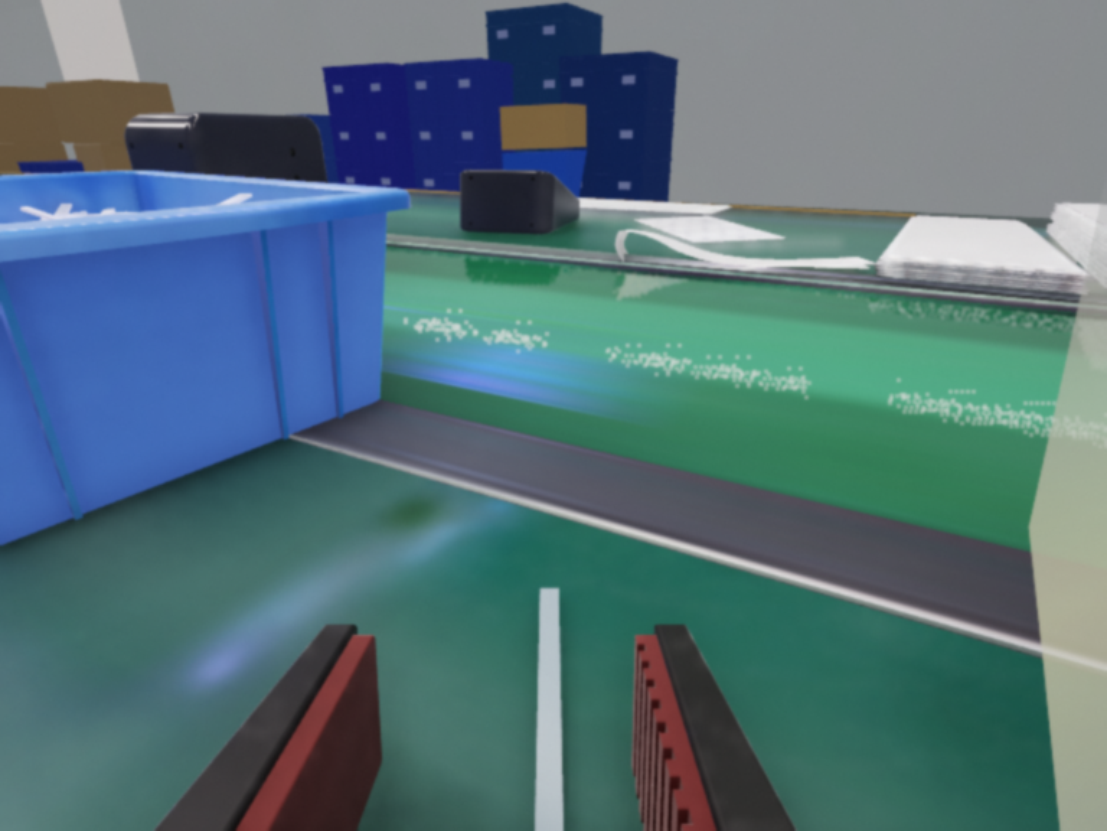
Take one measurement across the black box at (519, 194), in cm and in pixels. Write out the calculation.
Physical span ≈ 6.6 cm
Endpoints: (519, 170), (519, 233)
Span in pixels = 233 − 170 = 63 px
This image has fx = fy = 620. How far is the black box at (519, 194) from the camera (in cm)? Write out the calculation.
Depth = focal length × physical span ÷ span in pixels = 620 × 6.6 ÷ 63 = 65.0 cm
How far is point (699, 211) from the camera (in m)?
0.833
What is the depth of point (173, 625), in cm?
13.6
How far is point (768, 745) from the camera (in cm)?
10.9
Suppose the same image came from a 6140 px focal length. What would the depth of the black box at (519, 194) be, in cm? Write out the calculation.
Depth = focal length × physical span ÷ span in pixels = 6140 × 6.6 ÷ 63 = 643.2 cm
